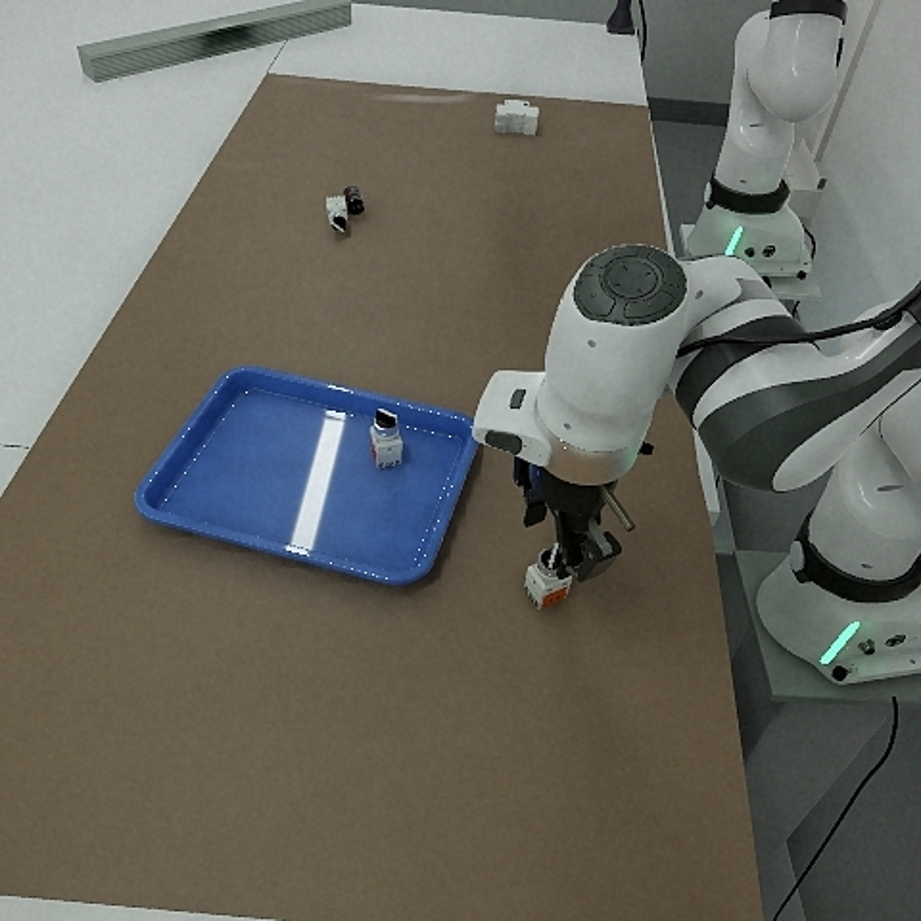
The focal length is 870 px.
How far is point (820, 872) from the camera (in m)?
1.45
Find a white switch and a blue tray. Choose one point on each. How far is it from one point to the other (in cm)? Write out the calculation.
White switch: pixel (388, 442), depth ≈ 98.3 cm
Blue tray: pixel (302, 486), depth ≈ 98.2 cm
Offset across the image ≈ 11.0 cm
Depth offset = 98.3 − 98.2 = 0.1 cm
Distance = √(offset across the image² + depth offset²) = √(11.0² + 0.1²) = 11.0 cm
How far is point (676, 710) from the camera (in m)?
0.81
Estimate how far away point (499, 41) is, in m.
2.00
